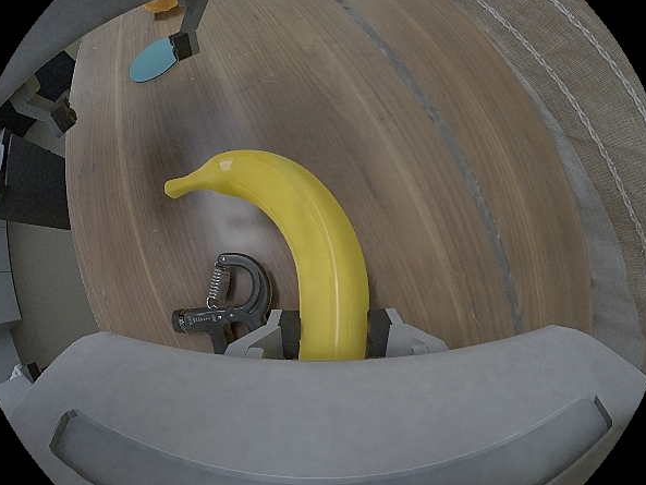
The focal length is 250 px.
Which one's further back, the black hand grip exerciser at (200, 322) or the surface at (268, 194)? The black hand grip exerciser at (200, 322).
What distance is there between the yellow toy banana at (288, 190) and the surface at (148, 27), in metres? Roughly 0.434 m.
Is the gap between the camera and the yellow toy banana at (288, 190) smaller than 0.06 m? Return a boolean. False
